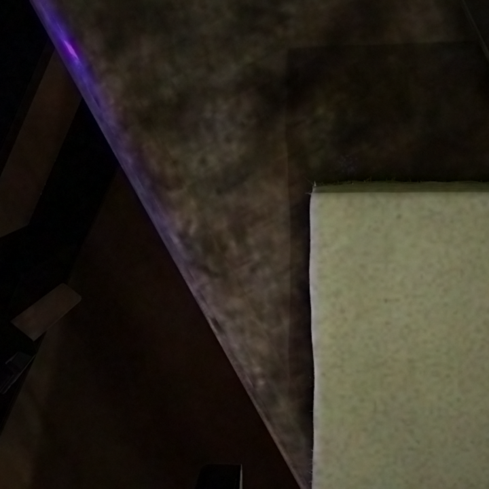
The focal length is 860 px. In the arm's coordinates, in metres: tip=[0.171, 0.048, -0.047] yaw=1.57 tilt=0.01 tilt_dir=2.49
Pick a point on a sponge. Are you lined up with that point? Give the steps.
Sponge: at (460, 310)
Where the gripper would land: (445, 416)
Error right in the picture ≈ 0.002 m
Error up in the picture ≈ 0.025 m
Picture right, in the arm's axes = (cos(yaw), sin(yaw)) = (cos(1.57), sin(1.57)) = (0.001, 1.000)
Picture up, in the arm's axes = (-sin(yaw), cos(yaw)) = (-1.000, 0.001)
Move = error right * picture right + error up * picture up = 0.002 * (0.001, 1.000) + 0.025 * (-1.000, 0.001) = (-0.025, 0.002) m
New position = tip + move = (0.171, 0.048) + (-0.025, 0.002) = (0.146, 0.050) m
Length of the move = sqrt((-0.025)^2 + 0.002^2) = 0.025 m
Lined up (within 0.02 m)? 0.025 >= 0.02, so no
